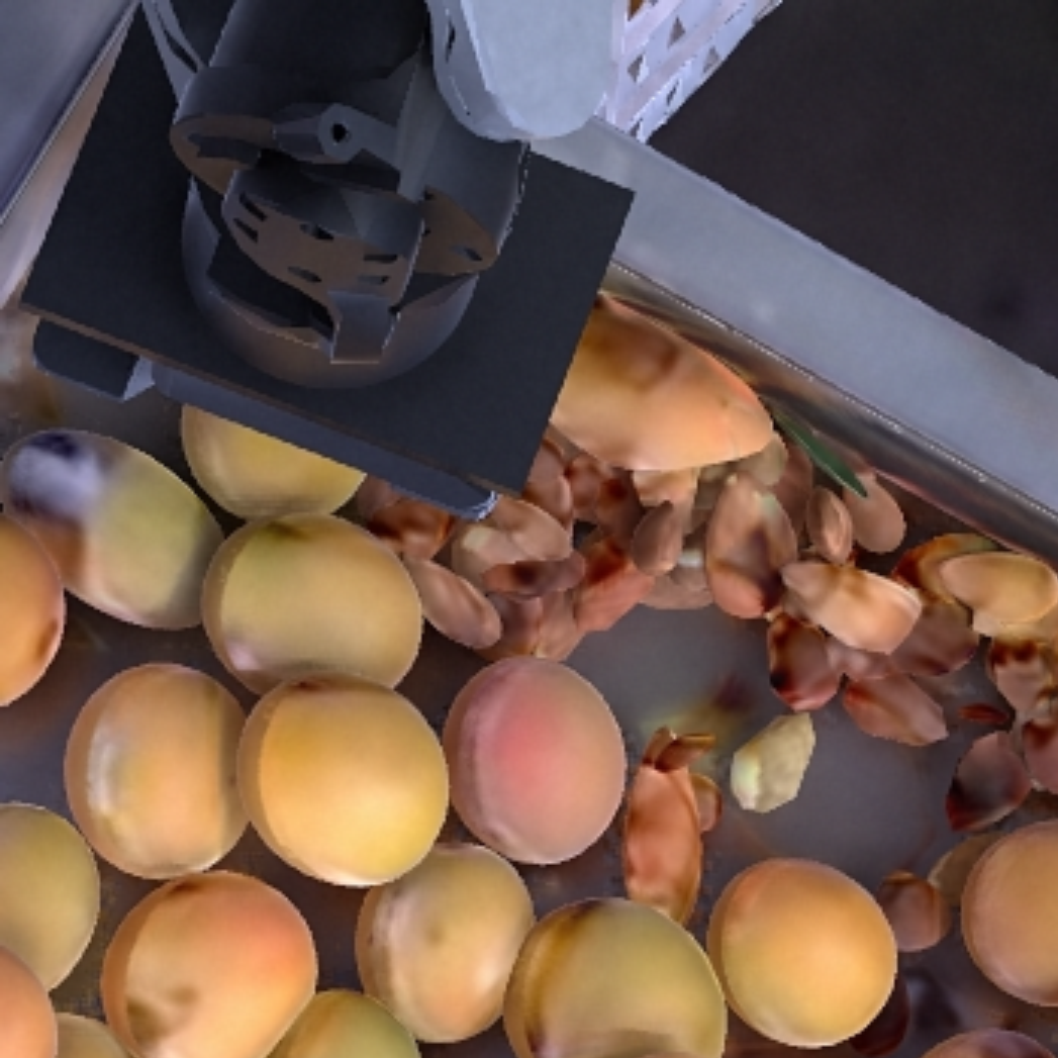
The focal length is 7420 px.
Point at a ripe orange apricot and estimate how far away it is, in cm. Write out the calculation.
Location: (228, 1004)
Edge pixels: (130, 1051), (284, 897)
Apparent span = sqrt((284 - 130)^2 + (1051 - 897)^2) = 218 px
True span ≈ 4.5 cm
Distance from the camera = focal length * true span / apparent span = 7420 * 4.5 / 218 = 153.2 cm
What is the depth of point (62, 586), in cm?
154.6
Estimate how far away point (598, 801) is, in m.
1.540
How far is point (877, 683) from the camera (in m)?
1.568
